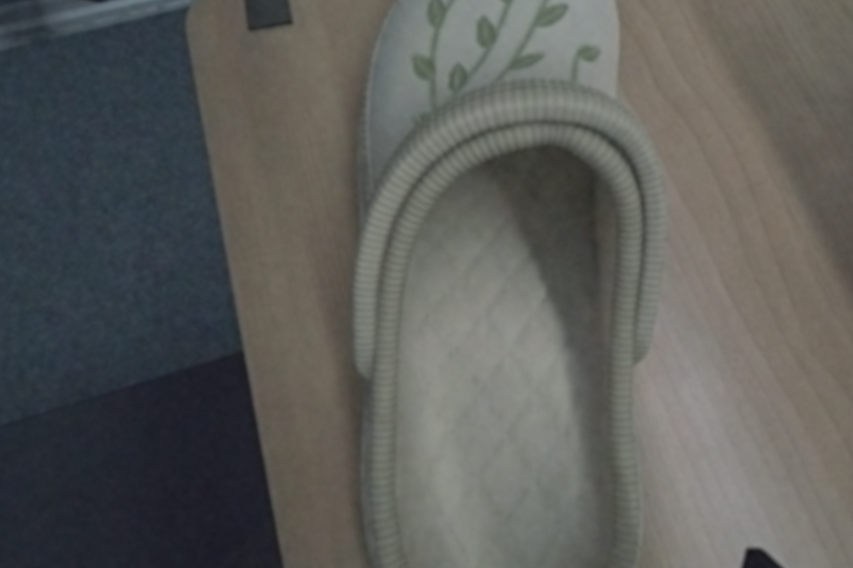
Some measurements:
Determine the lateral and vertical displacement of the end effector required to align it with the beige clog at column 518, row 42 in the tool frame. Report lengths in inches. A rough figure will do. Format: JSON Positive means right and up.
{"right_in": 0, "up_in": 4}

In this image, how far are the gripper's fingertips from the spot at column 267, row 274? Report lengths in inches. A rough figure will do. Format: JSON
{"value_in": 6}

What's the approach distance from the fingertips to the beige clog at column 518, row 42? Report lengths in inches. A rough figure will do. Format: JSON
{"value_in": 4}

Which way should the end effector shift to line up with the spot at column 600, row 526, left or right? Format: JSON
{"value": "right"}

